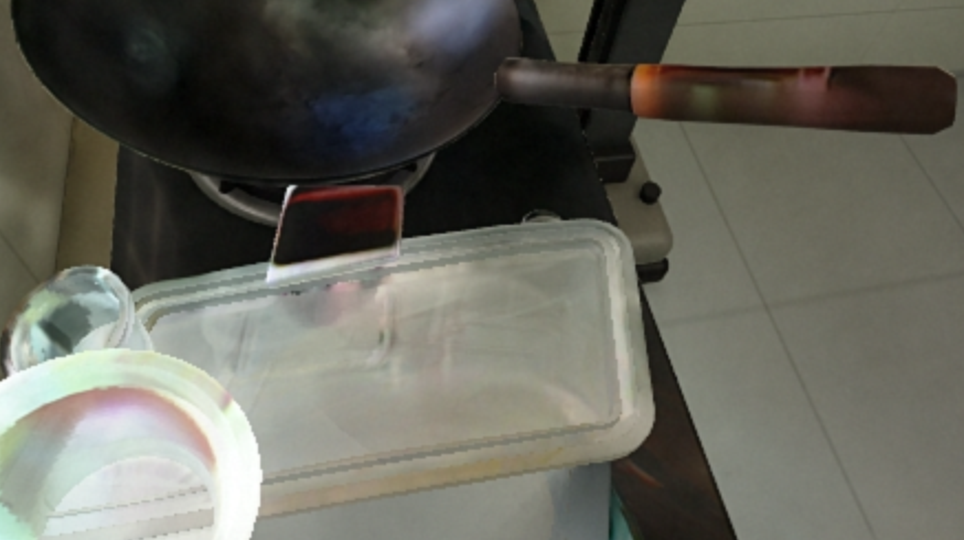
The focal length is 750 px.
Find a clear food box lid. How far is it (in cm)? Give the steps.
Position in the image: (380, 336)
Endpoints: (366, 185), (420, 491)
Apparent size = sqrt((420 - 366)^2 + (491 - 185)^2) = 311 px
Actual size ≈ 13.8 cm
Depth = focal length * actual size / apparent size = 750 * 13.8 / 311 = 33.3 cm
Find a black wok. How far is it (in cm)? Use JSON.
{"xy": [162, 60], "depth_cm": 57.7}
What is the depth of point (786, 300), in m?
1.66
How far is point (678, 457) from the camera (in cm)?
52.6
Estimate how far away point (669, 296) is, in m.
1.62
